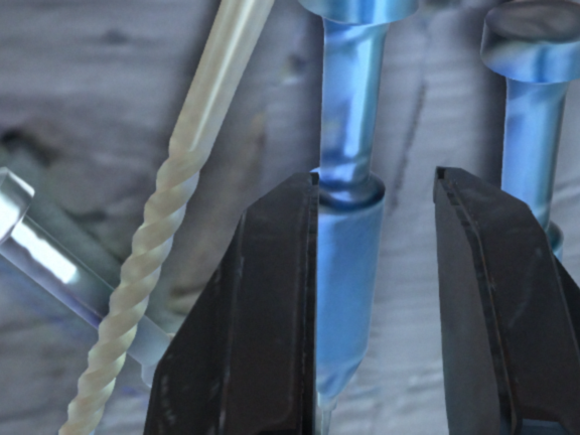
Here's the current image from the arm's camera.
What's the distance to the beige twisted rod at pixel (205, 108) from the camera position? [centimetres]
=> 13.5
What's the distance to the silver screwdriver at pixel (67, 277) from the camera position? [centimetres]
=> 15.3
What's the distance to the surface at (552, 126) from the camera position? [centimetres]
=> 13.2
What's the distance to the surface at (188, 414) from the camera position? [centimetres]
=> 8.3
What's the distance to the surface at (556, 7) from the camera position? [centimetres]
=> 12.9
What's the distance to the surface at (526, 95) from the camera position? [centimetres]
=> 12.9
